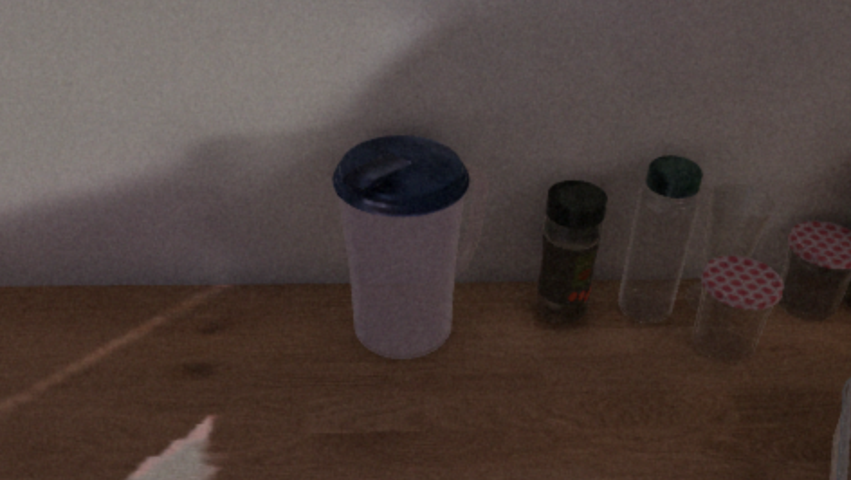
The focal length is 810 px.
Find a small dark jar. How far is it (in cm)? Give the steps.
Location: (554, 289)
Opposite edges: (541, 267), (592, 274)
Span in pixels = sqrt((592 - 541)**2 + (274 - 267)**2) = 51 px
Physical span ~ 5.9 cm
Depth = focal length * physical span / span in pixels = 810 * 5.9 / 51 = 93.7 cm
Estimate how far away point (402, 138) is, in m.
0.856
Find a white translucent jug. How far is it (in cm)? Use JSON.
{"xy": [395, 295], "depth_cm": 84.6}
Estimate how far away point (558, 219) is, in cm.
87.6
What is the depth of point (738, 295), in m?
0.865
